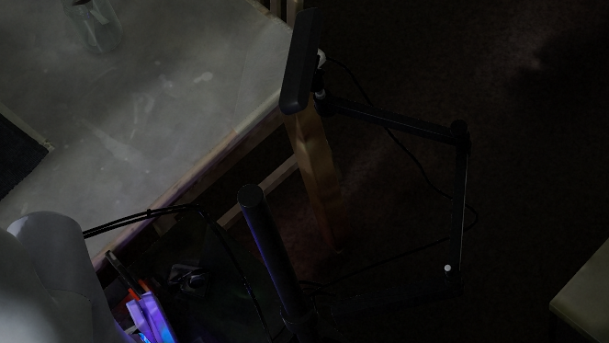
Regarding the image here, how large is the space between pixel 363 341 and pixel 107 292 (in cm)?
82.0

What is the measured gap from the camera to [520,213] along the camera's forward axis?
265.9 cm

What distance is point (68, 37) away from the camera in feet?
7.00

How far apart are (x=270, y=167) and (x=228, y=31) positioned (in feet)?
2.52

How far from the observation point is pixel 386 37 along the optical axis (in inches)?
115.72

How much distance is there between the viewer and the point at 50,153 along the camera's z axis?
2.02 m

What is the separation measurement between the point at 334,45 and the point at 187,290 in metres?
1.22

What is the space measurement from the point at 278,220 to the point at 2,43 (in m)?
0.84

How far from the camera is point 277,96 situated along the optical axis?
79.11 inches

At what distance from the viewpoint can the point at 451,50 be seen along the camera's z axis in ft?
9.49

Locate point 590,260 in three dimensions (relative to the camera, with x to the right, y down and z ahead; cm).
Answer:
(50.7, 15.8, 210.1)

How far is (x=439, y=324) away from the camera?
256.6cm

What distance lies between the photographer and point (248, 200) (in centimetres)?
135.0

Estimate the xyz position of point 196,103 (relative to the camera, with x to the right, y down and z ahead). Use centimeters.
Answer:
(-18.5, -11.6, 202.6)

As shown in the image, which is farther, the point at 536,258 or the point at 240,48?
the point at 536,258

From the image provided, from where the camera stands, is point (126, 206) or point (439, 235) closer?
point (126, 206)

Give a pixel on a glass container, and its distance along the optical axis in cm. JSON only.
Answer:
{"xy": [91, 20], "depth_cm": 201.8}
